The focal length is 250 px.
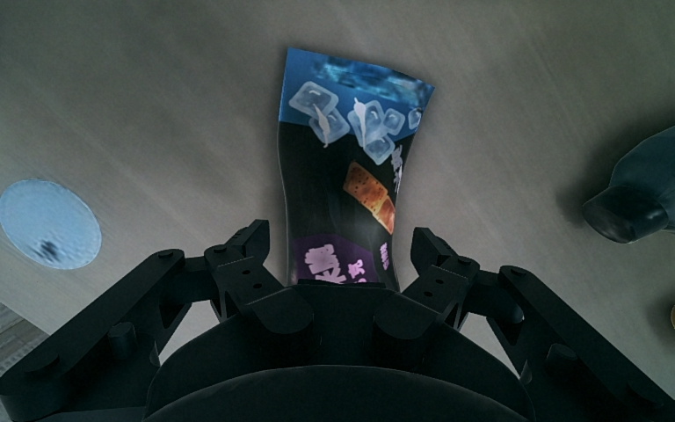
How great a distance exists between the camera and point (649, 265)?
204 millimetres

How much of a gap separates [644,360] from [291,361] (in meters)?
0.364

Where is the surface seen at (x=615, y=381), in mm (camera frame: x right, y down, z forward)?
(61, 37, 54)

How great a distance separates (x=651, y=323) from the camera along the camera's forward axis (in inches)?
8.71

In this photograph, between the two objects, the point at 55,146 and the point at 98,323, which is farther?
the point at 55,146

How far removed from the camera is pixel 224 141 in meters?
0.175

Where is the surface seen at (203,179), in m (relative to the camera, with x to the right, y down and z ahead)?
(-0.099, -0.023, 0.184)

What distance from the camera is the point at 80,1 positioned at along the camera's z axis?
0.151 m

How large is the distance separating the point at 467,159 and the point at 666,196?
111 mm

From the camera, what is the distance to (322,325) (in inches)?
2.65

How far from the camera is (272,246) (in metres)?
0.200

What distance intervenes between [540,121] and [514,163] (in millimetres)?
30

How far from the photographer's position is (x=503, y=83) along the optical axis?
16.3 cm

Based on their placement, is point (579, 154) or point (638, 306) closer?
point (579, 154)

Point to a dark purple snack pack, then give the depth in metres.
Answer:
[347,161], 0.152 metres

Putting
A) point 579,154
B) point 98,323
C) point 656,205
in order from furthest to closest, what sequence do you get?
point 579,154
point 656,205
point 98,323

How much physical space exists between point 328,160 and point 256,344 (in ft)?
0.367

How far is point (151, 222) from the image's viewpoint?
0.195 metres
